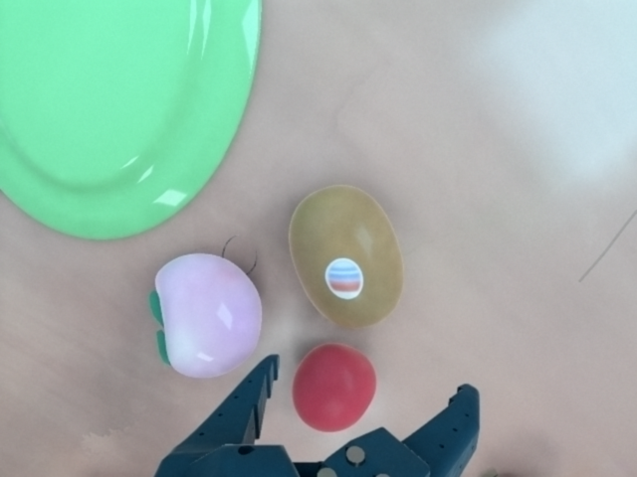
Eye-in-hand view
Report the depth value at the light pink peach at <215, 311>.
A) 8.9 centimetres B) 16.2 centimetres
B
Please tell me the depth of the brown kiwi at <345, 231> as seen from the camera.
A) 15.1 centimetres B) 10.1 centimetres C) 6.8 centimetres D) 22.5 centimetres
A
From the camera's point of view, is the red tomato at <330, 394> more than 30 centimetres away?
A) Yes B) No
B
